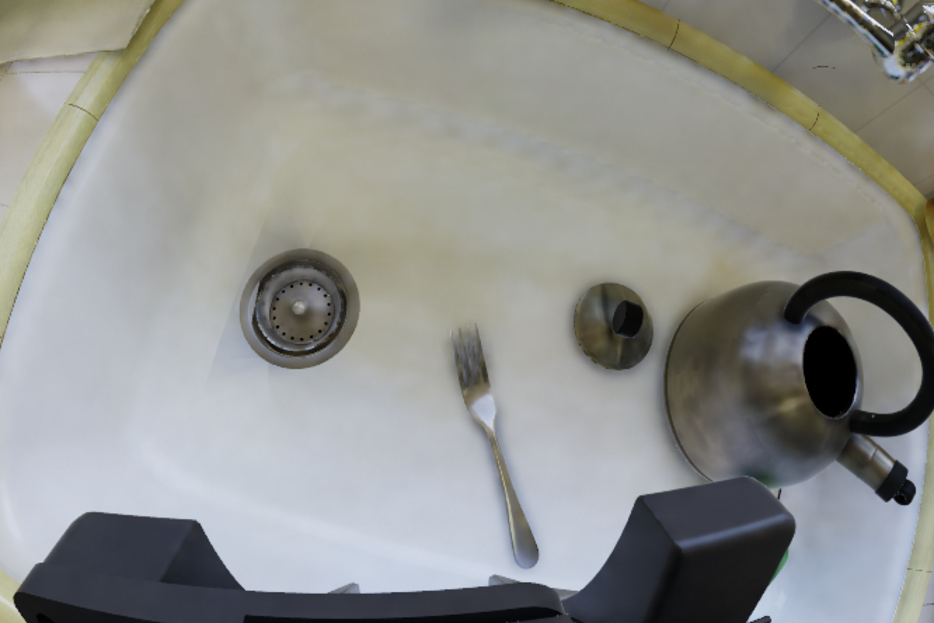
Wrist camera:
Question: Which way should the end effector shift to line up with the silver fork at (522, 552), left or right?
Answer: Looks like right.

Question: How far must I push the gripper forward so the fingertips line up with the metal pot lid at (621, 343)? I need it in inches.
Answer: 10 in.

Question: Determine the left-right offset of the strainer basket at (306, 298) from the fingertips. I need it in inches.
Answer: From here, 4 in left.

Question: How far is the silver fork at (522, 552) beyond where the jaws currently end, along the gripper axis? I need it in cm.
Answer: Approx. 16 cm.

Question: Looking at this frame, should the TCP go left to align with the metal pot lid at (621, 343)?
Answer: no

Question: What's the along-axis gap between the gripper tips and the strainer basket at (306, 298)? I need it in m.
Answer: Looks like 0.29 m.

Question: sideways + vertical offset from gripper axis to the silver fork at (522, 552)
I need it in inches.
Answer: You'd move 3 in right and 6 in down.

